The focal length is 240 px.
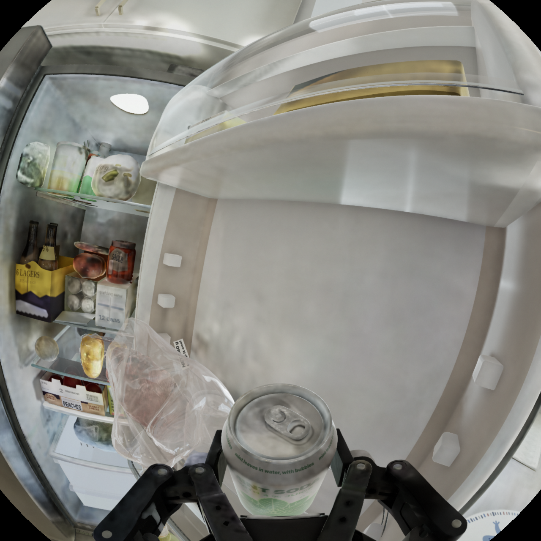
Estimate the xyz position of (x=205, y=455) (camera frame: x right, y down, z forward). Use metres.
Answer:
(-0.038, 0.107, 0.106)

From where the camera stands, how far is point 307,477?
0.084m

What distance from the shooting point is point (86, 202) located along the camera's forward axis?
1.977ft

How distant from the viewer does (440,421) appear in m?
0.139

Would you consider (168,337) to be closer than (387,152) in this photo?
No

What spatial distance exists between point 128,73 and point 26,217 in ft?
1.394

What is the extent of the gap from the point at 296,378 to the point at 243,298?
0.386ft

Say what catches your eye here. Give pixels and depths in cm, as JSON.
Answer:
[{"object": "cream round pack", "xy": [114, 176], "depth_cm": 44.7}, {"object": "crisper drawer", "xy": [120, 496], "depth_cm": 50.3}, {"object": "soda can", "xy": [296, 425], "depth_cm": 10.6}]

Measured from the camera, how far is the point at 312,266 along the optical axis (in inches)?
9.43

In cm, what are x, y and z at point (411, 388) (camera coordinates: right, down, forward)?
(12.2, 10.2, 16.5)

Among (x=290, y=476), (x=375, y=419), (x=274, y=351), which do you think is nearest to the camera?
(x=290, y=476)

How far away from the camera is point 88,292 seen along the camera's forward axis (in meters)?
0.519

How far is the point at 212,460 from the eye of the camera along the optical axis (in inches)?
3.80

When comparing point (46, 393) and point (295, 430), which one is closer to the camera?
point (295, 430)

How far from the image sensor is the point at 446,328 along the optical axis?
6.07 inches

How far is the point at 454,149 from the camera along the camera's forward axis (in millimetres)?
74

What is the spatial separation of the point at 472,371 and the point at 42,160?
2.707 ft

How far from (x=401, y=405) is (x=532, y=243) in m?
0.166
